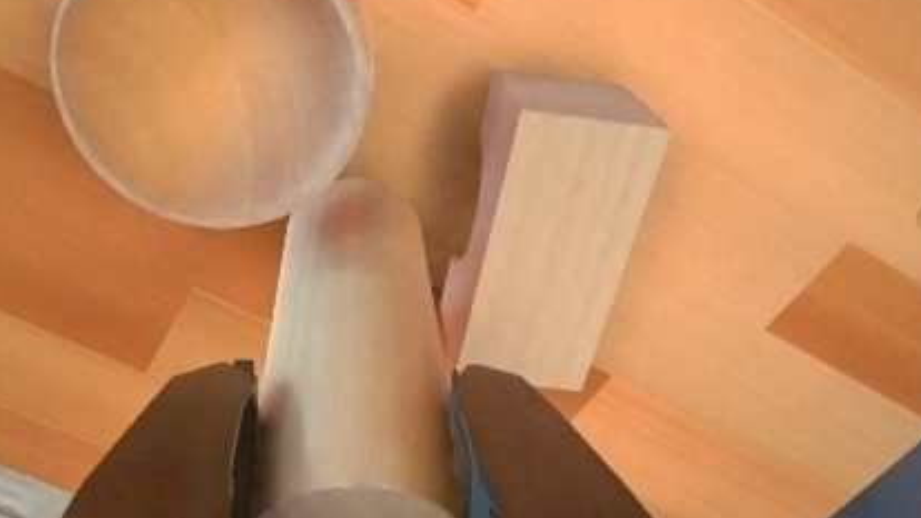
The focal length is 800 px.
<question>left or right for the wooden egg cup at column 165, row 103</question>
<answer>Left.</answer>
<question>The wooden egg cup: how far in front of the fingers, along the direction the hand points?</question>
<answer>3.2 centimeters.</answer>
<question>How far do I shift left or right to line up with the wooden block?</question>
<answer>Right by 3.9 centimeters.</answer>
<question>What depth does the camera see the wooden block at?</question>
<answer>16.4 centimeters.</answer>
